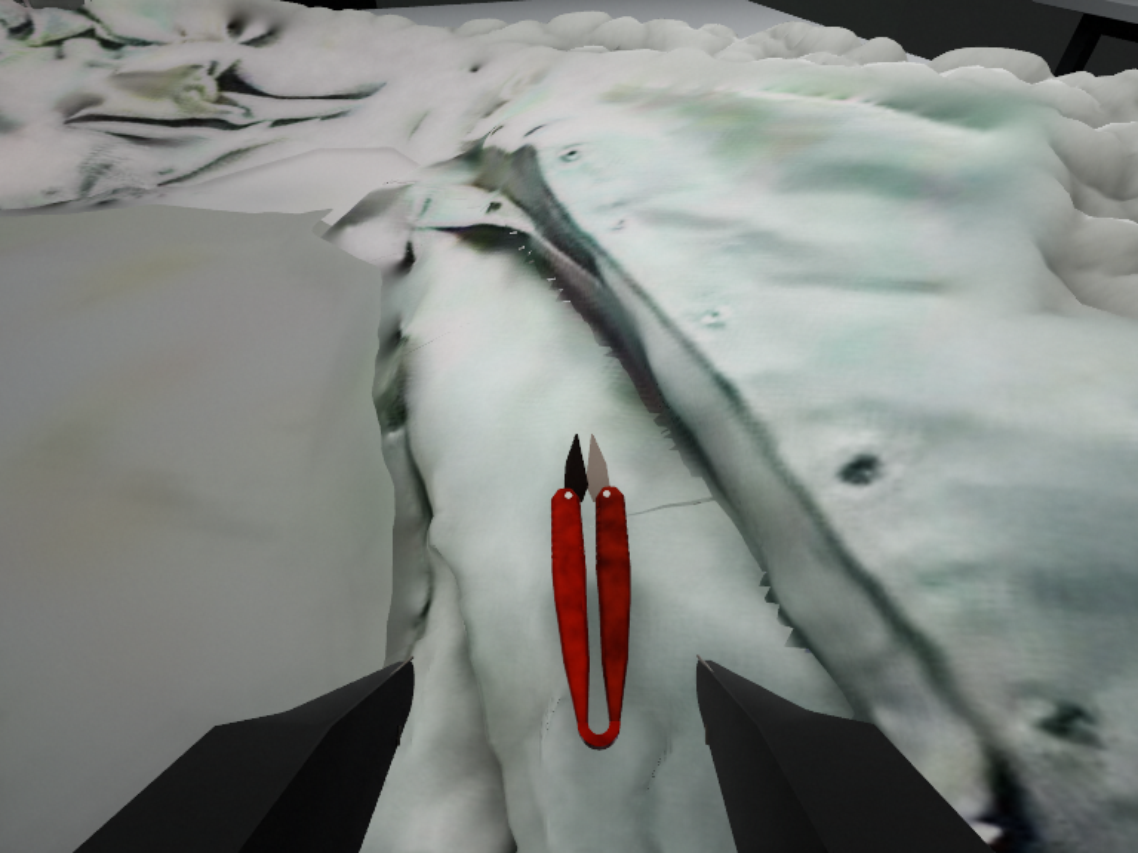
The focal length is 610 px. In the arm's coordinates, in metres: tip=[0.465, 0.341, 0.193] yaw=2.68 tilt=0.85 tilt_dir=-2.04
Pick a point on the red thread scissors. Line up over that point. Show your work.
Red thread scissors: at (615, 619)
Where the gripper would land: (557, 849)
Gap right in the picture ≈ 0.018 m
Gap up in the picture ≈ 0.055 m
Picture right, in the arm's axes = (cos(yaw), sin(yaw)) = (cos(2.68), sin(2.68)) = (-0.895, 0.445)
Picture up, in the arm's axes = (-sin(yaw), cos(yaw)) = (-0.445, -0.895)
Move = gap right * picture right + gap up * picture up = 0.018 * (-0.895, 0.445) + 0.055 * (-0.445, -0.895) = (-0.041, -0.041) m
Goal = tip + move = (0.465, 0.341) + (-0.041, -0.041) = (0.424, 0.300) m
Length of the move = sqrt((-0.041)^2 + (-0.041)^2) = 0.058 m
Lined up before the move (within 0.02 m)? 0.058 >= 0.02, so no
